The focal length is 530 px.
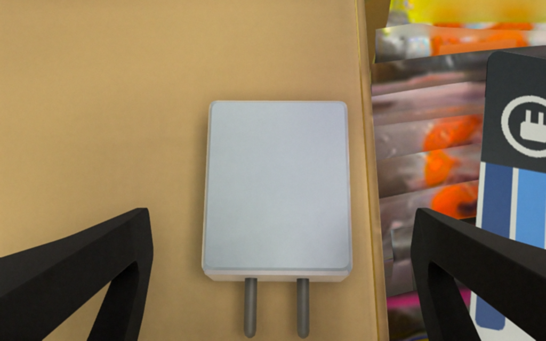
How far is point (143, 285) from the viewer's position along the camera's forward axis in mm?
125

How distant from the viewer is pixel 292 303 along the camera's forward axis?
18.0 cm

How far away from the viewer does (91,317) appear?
7.10 inches

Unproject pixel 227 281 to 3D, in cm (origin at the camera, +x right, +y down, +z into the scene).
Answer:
(-1.5, 3.8, 18.3)

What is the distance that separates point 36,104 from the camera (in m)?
0.20

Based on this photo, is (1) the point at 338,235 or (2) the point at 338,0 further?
(2) the point at 338,0

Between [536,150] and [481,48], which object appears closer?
[536,150]

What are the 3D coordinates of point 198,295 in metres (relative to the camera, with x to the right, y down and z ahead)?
(-0.026, 0.043, 0.182)

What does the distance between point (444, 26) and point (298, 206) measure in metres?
0.11

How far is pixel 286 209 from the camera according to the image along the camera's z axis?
0.17 meters

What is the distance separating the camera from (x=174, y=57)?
8.19 inches

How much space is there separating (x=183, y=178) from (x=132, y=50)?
57mm

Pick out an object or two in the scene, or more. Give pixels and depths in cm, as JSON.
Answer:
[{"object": "wall charger adapter", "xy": [256, 171], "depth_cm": 16.9}]

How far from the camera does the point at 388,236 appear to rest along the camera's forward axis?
207mm

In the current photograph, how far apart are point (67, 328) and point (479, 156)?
163 mm

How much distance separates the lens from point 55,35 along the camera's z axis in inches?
8.35

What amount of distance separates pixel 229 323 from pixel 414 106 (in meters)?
0.11

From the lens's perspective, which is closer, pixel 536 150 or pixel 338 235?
pixel 338 235
